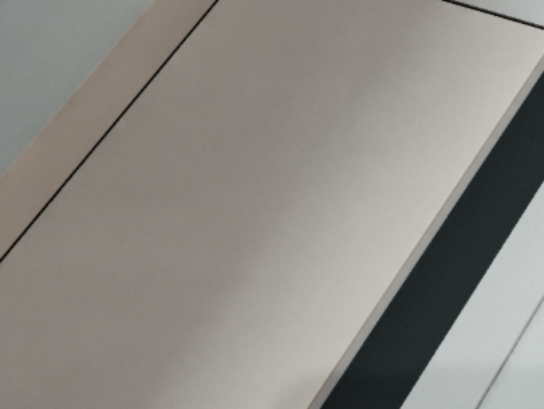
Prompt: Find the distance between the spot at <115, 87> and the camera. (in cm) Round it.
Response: Depth: 54 cm.

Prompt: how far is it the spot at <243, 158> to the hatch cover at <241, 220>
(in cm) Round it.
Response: Best guess: 2 cm.

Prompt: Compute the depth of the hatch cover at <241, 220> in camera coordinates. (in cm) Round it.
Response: 51 cm.

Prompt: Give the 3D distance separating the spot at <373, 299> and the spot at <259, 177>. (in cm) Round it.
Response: Close to 4 cm.

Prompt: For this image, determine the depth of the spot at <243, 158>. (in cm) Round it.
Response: Roughly 52 cm from the viewpoint.

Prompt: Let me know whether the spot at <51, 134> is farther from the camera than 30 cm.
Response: Yes

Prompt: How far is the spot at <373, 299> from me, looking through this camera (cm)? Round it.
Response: 49 cm.

